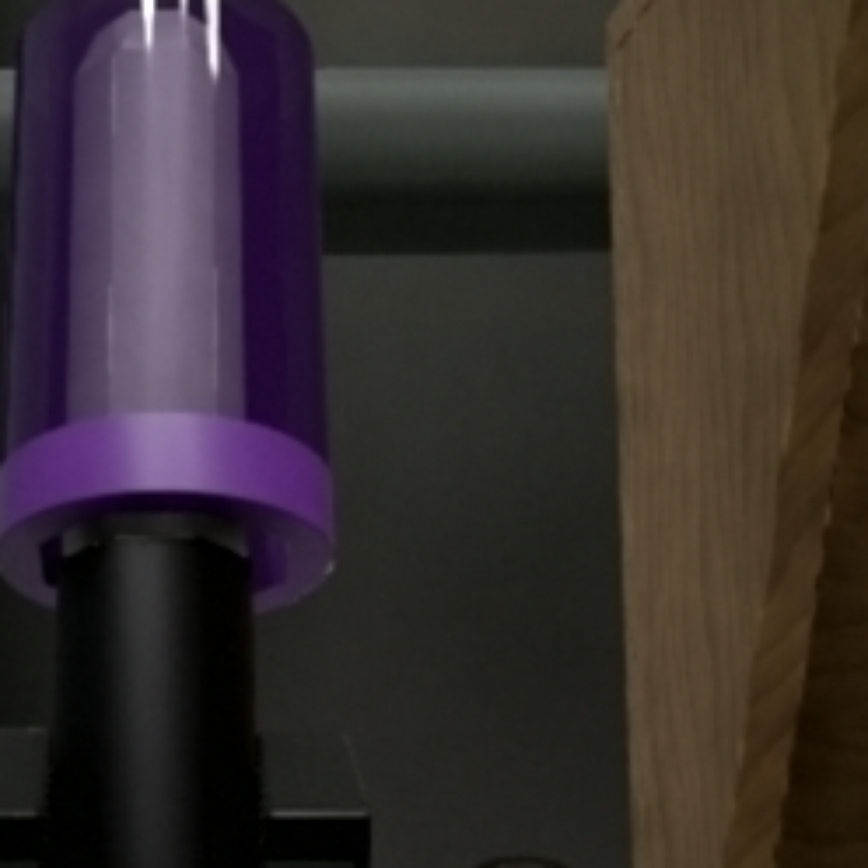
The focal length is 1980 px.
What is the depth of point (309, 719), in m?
0.60
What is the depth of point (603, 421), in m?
0.59
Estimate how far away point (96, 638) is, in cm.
15.6
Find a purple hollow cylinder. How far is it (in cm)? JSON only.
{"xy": [148, 103], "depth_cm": 17.2}
